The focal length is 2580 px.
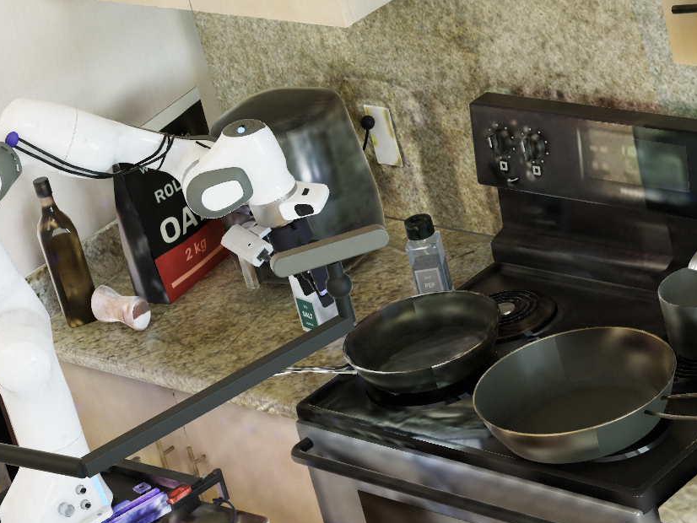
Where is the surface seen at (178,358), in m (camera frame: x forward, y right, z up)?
(4.782, -0.315, -0.179)

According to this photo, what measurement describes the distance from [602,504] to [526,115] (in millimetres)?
867

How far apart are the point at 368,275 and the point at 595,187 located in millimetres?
584

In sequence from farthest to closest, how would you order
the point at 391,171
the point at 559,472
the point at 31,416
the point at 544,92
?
the point at 391,171 → the point at 544,92 → the point at 31,416 → the point at 559,472

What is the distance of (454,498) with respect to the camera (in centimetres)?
414.3

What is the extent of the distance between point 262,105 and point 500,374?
3.148 feet

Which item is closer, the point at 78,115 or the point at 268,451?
the point at 78,115

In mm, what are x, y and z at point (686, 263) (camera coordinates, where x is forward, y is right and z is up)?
(4464, 584, -4)

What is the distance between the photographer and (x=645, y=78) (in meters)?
4.451

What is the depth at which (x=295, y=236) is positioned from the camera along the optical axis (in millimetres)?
4331

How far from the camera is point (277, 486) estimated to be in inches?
185.24

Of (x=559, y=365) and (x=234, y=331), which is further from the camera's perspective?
(x=234, y=331)

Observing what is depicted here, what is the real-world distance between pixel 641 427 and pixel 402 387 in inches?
19.45

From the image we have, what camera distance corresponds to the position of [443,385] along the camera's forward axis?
14.192ft

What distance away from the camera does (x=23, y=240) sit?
5.021m

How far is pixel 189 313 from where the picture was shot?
4943 mm

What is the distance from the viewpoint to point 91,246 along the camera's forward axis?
201.86 inches
